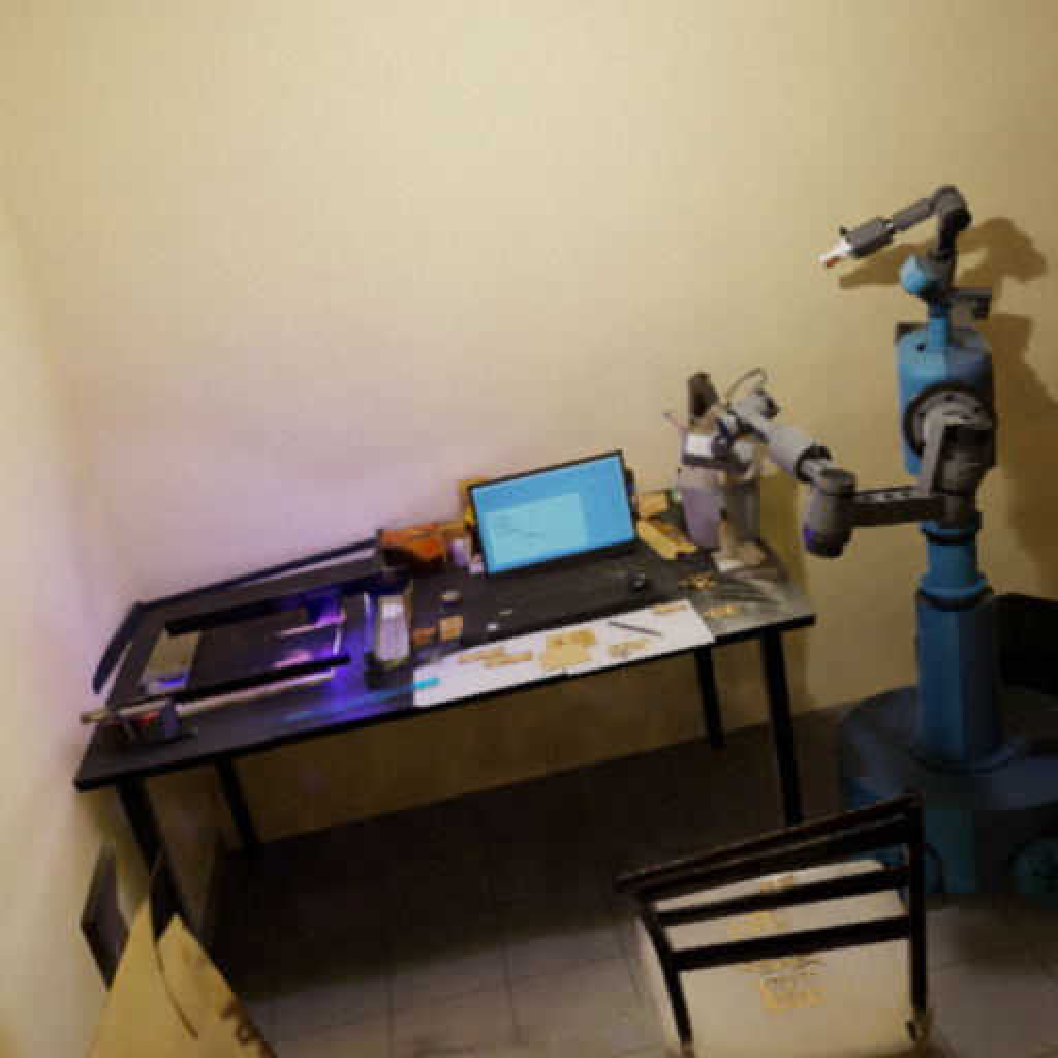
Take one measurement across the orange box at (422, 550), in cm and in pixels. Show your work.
Actual size ~ 14.6 cm
Edges: (384, 557), (444, 547)
Apparent size = sqrt((444 - 384)**2 + (557 - 547)**2) = 61 px
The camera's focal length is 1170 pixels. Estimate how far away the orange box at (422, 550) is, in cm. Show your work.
Depth = focal length * actual size / apparent size = 1170 * 14.6 / 61 = 280.0 cm
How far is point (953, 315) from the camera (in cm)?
275.7
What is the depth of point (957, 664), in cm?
249.2
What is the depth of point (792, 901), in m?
1.580
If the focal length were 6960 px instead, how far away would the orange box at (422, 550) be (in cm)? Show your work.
Depth = focal length * actual size / apparent size = 6960 * 14.6 / 61 = 1665.8 cm
